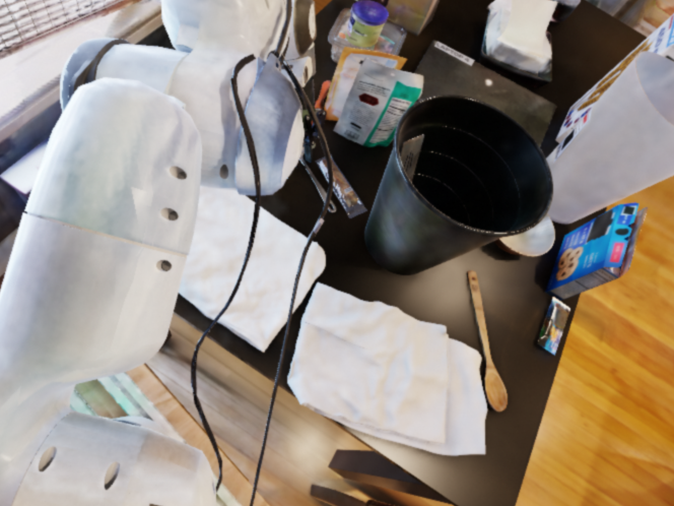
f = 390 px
[request] Please verify whether the lens is less than 60 cm from the shiny snack packet located at <551, 324>. Write 1 for yes and 0 for no.
[reply] 0
[request] Quick one: depth of the white towel located at <375, 373> in centimeters?
[reply] Around 72.8 cm
[request] Straight-line distance, the wooden spoon located at <494, 393> to the white towel located at <375, 373> in centimeters?
[reply] Around 26.0 cm
[request] Point <570, 334> is how far from the camera in centimeters?
[reply] Around 192.0 cm
[request] Which of point <256, 438> and the translucent white bin located at <612, 142> is the camera farther from?
[reply] Point <256, 438>
[request] Range to the wooden spoon located at <494, 393> in centimeters?
[reply] Around 80.3 cm
[request] What's the camera's distance to point <193, 153> in centimeters?
[reply] Around 26.9 cm
[request] Tell me the distance between the camera and the black bin located at <466, 190>. Report lengths in centimeters.
[reply] Around 84.7 cm
